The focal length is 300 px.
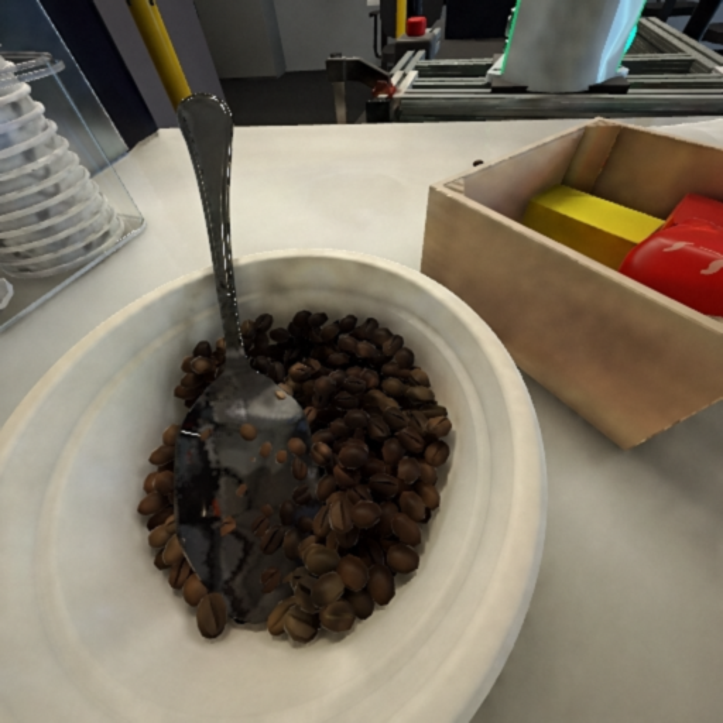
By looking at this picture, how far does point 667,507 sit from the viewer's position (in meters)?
0.113

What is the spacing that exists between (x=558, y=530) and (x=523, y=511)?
65 mm

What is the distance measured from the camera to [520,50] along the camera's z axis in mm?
406

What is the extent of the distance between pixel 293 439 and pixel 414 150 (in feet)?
1.112

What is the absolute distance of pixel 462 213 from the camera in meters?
0.134

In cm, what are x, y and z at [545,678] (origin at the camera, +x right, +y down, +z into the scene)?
(5.5, 9.4, 8.9)

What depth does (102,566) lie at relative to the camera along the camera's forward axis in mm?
87

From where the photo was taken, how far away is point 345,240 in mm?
230

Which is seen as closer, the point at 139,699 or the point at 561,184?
the point at 139,699

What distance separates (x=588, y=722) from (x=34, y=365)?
0.287m

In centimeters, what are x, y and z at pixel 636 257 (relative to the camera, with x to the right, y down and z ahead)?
(12.1, -4.6, 13.2)

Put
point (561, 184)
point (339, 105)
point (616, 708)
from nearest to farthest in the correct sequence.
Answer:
point (616, 708)
point (561, 184)
point (339, 105)

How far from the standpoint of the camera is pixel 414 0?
0.666 meters

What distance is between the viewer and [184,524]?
0.323ft

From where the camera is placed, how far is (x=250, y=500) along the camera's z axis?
4.31 inches

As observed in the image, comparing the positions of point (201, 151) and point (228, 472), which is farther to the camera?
point (201, 151)

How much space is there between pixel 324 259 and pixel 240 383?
0.062 m
